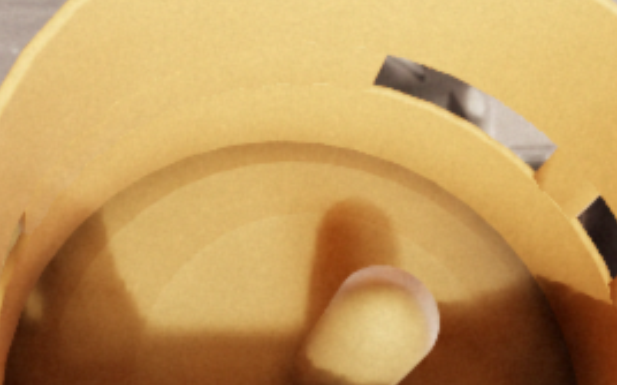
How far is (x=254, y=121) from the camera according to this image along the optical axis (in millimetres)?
357

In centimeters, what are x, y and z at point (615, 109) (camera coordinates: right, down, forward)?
(8.9, -2.4, 29.6)

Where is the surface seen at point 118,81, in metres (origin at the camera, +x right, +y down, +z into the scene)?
(-0.049, -0.028, 0.288)

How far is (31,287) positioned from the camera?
0.329 m

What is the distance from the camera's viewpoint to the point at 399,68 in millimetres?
638

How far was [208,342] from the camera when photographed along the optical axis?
314mm

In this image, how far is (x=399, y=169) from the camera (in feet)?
1.236

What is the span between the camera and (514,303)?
35.3 centimetres

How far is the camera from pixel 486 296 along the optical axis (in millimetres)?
347

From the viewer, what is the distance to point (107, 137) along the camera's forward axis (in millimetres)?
310

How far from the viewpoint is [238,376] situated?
309 millimetres

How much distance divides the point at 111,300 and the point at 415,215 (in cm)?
10.4

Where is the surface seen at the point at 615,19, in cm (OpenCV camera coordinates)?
(8.2, -4.7, 27.5)

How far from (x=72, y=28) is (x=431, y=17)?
108mm
